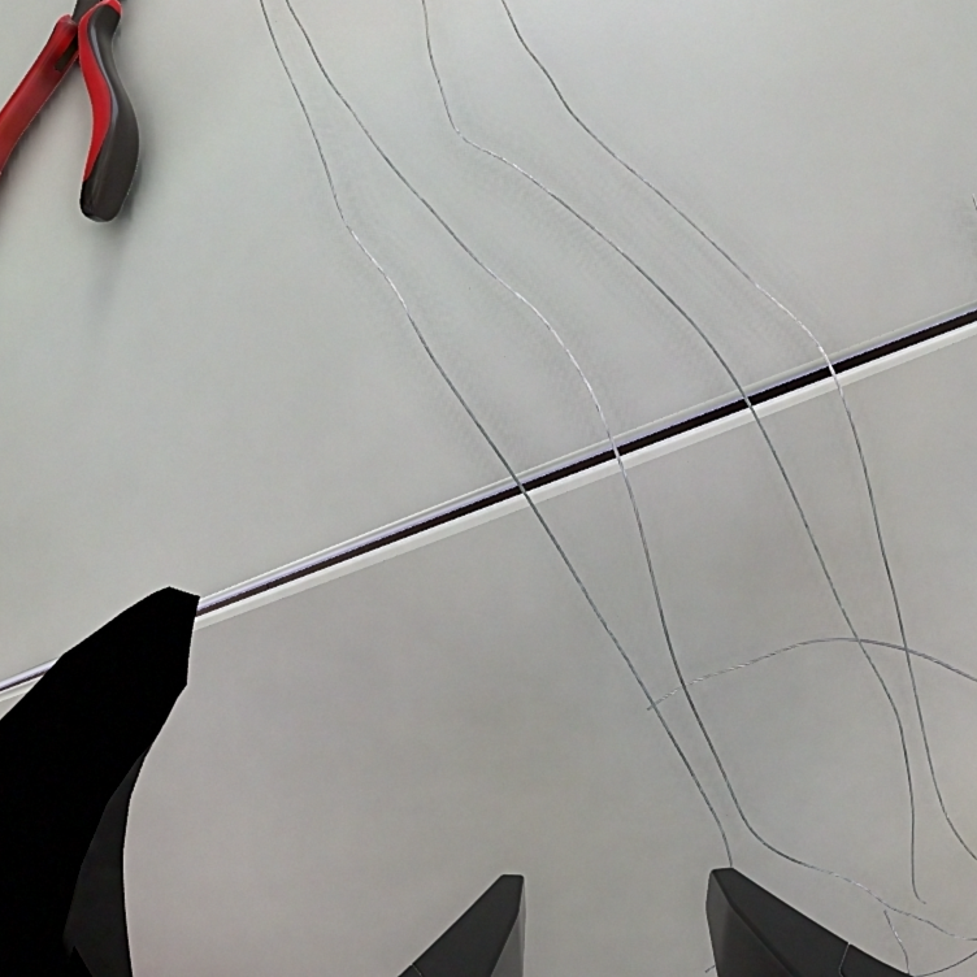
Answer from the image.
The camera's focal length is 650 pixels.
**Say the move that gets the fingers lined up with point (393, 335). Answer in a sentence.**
The sideways and vertical offset from the gripper's axis to point (393, 335) is 5 centimeters left and 11 centimeters up.

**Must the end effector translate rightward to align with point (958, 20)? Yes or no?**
yes

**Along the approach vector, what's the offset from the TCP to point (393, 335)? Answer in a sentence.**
For the fingertips to be even with point (393, 335), the arm must advance 4 centimeters.

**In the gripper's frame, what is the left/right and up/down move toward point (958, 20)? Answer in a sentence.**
Aligning the claw with point (958, 20) in the end effector's frame takes 11 centimeters right and 21 centimeters up.

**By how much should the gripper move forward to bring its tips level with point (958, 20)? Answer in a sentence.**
The remaining forward travel before the fingers are even with point (958, 20) is 4 centimeters.

